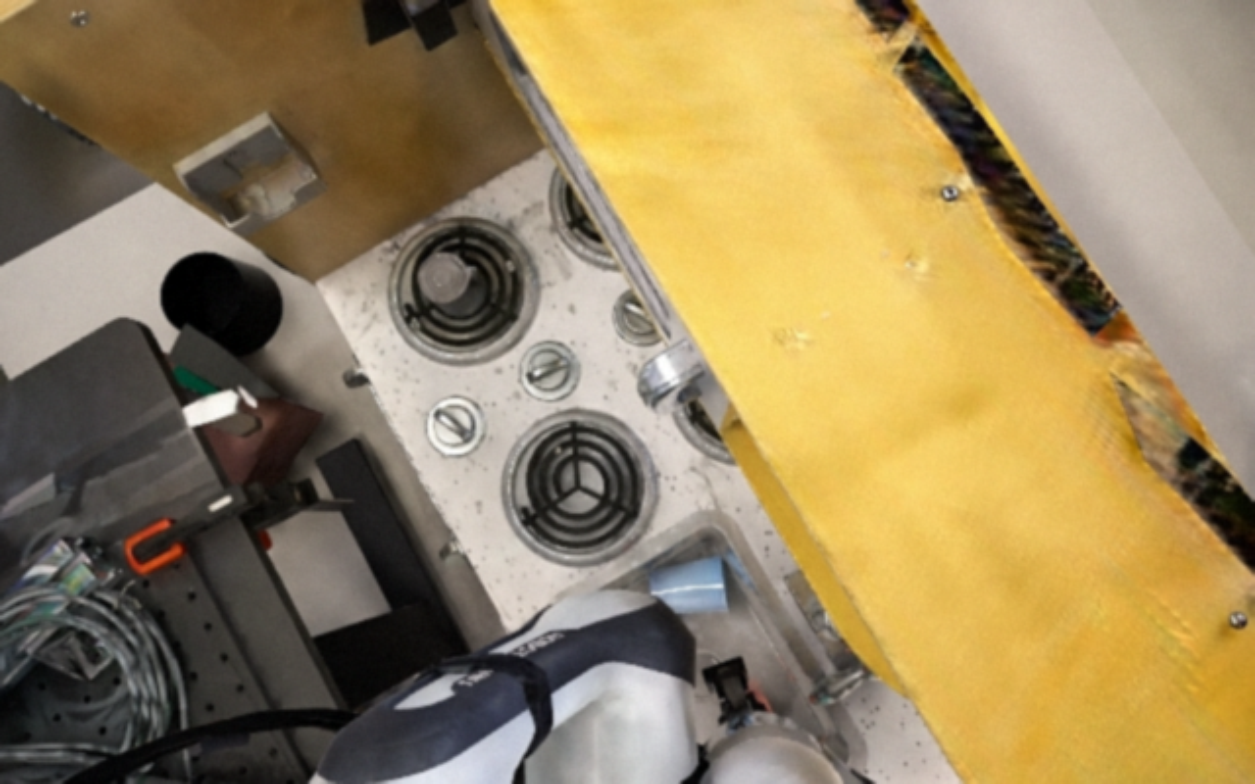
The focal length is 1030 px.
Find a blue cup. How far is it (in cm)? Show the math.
Pixel: (685, 585)
Edge pixels: (684, 564), (691, 613)
Span in pixels = √((691 - 684)² + (613 - 564)²) = 49 px
Physical span ≈ 4.2 cm
Distance = focal length · physical span / span in pixels = 1030 · 4.2 / 49 = 88.3 cm
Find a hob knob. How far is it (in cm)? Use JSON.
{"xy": [544, 367], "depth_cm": 88.3}
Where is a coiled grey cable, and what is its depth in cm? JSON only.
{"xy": [134, 614], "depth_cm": 72.0}
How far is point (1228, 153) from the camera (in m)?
1.457
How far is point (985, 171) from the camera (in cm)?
47.4
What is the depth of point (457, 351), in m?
0.901
